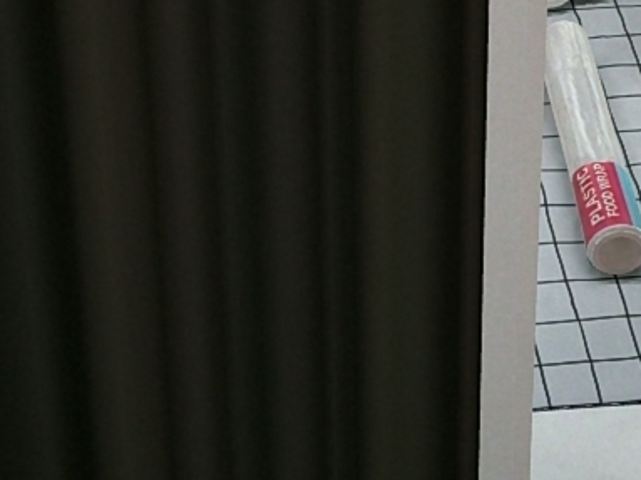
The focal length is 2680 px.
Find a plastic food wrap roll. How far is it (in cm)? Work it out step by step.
Location: (596, 154)
Edges: (564, 155), (617, 139)
Size in pixels = sqrt((617 - 564)**2 + (155 - 139)**2) = 55 px
Physical size ~ 4.5 cm
Distance = focal length * physical size / size in pixels = 2680 * 4.5 / 55 = 219.3 cm
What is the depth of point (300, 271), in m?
1.254
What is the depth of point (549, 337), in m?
2.050
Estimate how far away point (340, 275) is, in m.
1.248
